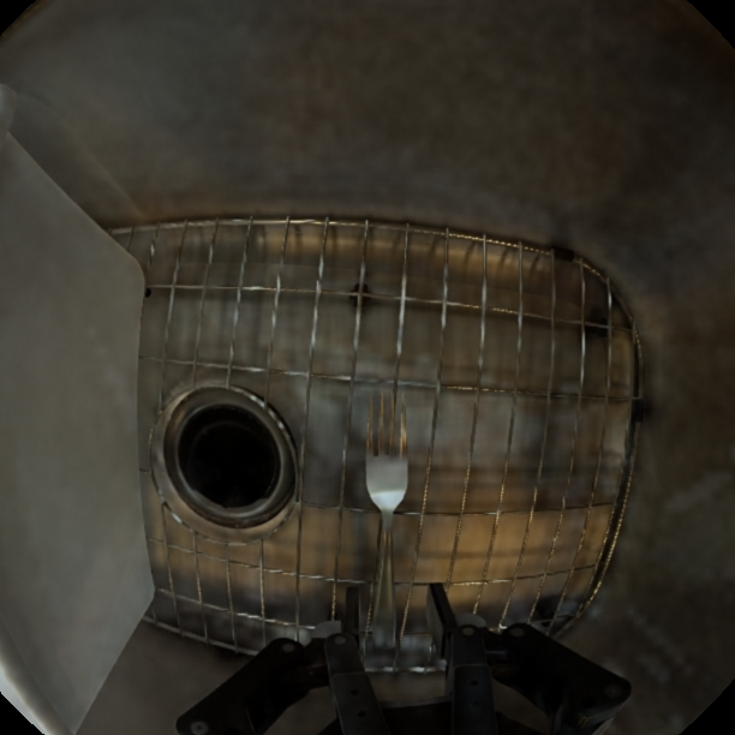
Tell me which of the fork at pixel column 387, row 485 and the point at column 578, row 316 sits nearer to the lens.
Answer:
the fork at pixel column 387, row 485
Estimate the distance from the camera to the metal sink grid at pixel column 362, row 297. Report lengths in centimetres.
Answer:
20.7 cm
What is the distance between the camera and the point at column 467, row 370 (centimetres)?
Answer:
24.1 cm
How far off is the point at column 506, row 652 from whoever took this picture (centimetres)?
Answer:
8.5 cm
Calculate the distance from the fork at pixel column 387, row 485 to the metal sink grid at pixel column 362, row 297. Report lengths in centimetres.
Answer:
11.8 cm
